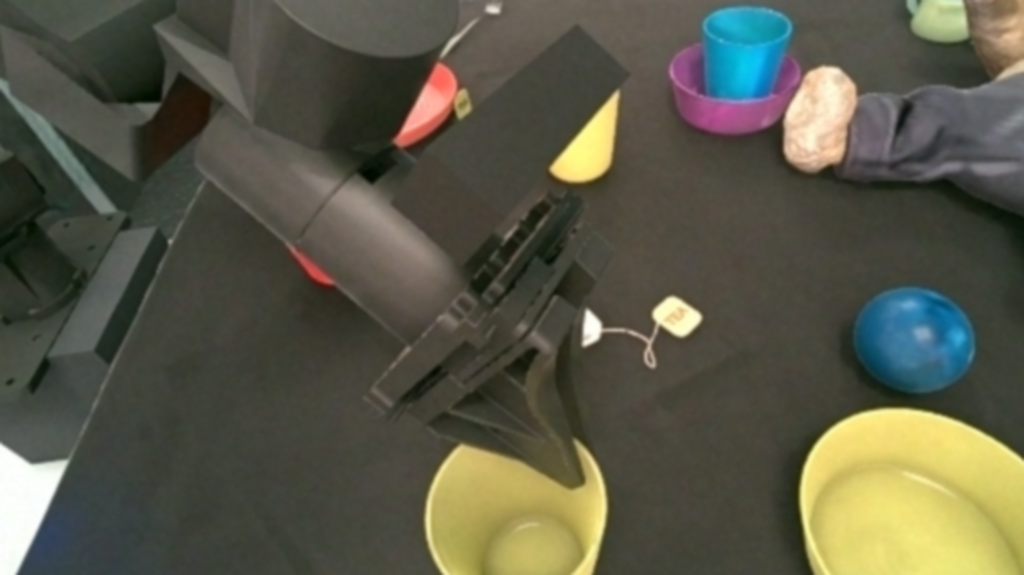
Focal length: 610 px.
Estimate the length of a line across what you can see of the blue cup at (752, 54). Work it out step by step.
Physical size ≈ 6.8 cm
Opposite edges: (704, 54), (783, 54)
Size in pixels = 783 − 704 = 79 px
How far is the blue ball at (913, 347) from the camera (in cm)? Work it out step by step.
Physical size ≈ 6.0 cm
Opposite edges: (913, 287), (913, 392)
Size in pixels = 392 − 287 = 105 px
Distance = focal length × physical size / size in pixels = 610 × 6.0 / 105 = 34.9 cm
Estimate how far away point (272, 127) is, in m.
0.186
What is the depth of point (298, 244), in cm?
22.4
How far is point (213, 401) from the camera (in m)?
0.419
